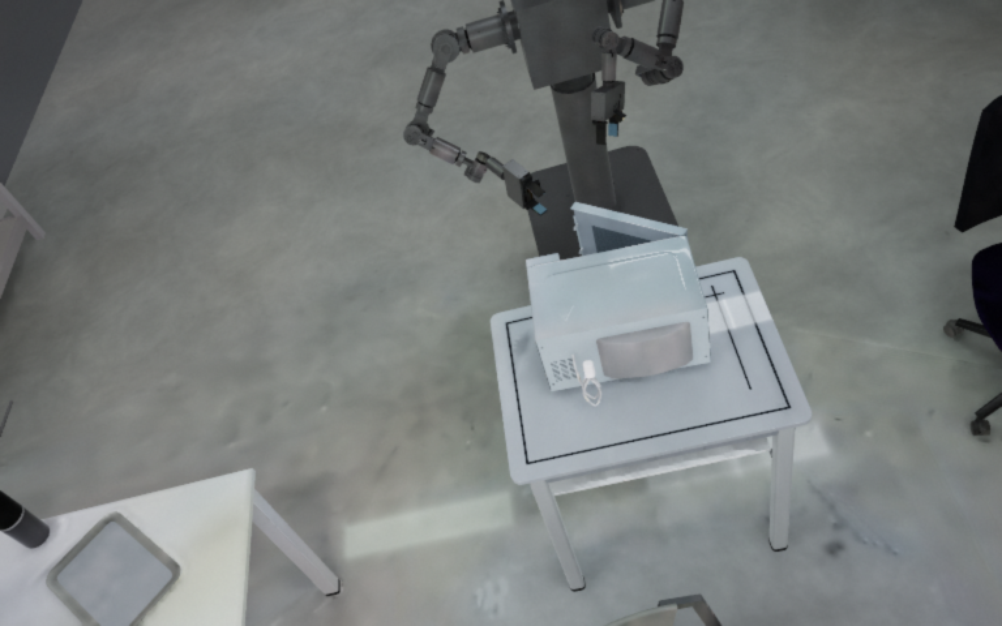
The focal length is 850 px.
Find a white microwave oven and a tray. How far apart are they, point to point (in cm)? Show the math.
White microwave oven: pixel (636, 311), depth ≈ 218.1 cm
Tray: pixel (116, 564), depth ≈ 237.5 cm
Difference across the image ≈ 159.5 cm
Depth difference = 237.5 - 218.1 = 19.4 cm
Straight-line distance = √(difference across the image² + depth difference²) = √(159.5² + 19.4²) = 160.7 cm
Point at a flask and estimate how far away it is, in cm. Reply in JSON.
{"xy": [31, 531], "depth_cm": 243.1}
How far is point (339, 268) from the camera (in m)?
4.085
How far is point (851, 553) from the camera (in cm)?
269.4
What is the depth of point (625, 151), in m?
3.520
